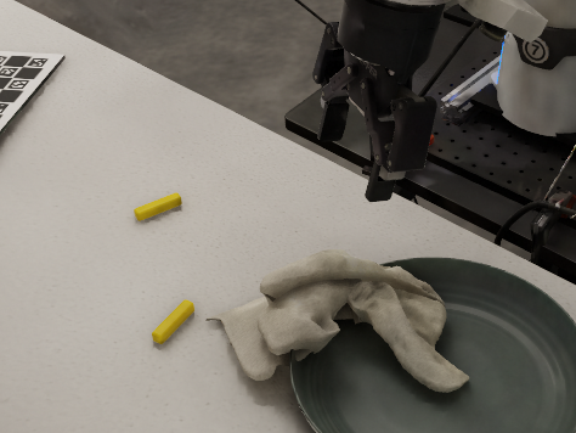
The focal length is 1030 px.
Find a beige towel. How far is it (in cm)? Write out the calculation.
Location: (260, 343)
Edge pixels: (227, 310), (444, 324)
Size in pixels = √((444 - 227)² + (324 - 310)²) = 217 px
True size ≈ 20.2 cm
Distance = focal length · true size / size in pixels = 1030 · 20.2 / 217 = 95.9 cm
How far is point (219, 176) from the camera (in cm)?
114.8
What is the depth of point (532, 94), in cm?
123.0
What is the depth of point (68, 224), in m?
1.110
